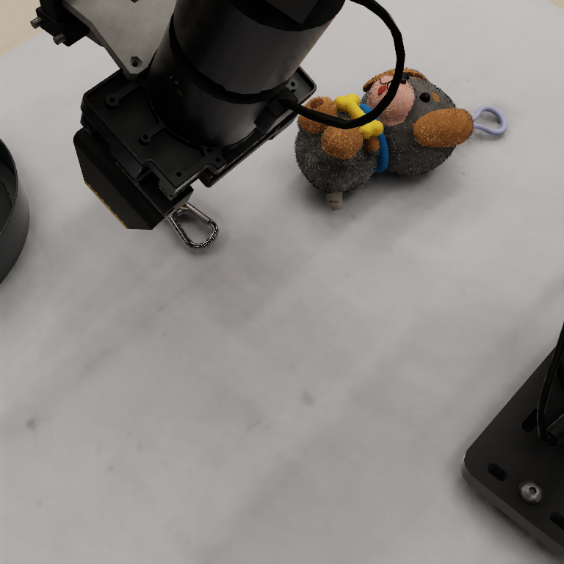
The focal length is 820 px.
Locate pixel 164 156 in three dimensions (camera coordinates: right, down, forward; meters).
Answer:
(-0.055, -0.058, 0.381)

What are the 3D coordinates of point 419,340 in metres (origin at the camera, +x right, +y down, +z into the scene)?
(0.077, 0.033, 0.460)

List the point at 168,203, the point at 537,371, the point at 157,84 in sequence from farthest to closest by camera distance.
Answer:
the point at 537,371, the point at 168,203, the point at 157,84

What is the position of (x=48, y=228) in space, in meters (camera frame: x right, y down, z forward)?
(-0.142, -0.033, 0.501)

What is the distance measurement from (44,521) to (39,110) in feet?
0.937

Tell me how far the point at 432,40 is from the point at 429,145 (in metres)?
0.150

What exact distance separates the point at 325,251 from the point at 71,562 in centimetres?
22.3

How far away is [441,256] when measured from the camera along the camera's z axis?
493mm

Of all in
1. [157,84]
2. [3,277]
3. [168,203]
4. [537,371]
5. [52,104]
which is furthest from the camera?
[52,104]

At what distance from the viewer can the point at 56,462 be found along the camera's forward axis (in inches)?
16.41

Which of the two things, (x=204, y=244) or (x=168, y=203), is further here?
(x=204, y=244)

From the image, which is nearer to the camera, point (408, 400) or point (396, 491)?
point (396, 491)

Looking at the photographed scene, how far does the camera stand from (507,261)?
1.614ft

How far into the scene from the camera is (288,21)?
29.4cm

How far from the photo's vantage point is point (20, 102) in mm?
561

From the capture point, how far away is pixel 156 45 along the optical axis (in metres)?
0.385

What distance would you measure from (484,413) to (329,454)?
0.284 feet

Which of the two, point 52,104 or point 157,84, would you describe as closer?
point 157,84

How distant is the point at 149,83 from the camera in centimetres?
37.8

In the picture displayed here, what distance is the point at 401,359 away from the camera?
453mm

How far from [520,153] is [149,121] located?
271 mm

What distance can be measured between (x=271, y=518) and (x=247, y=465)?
0.030 meters

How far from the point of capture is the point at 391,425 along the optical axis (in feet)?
1.414
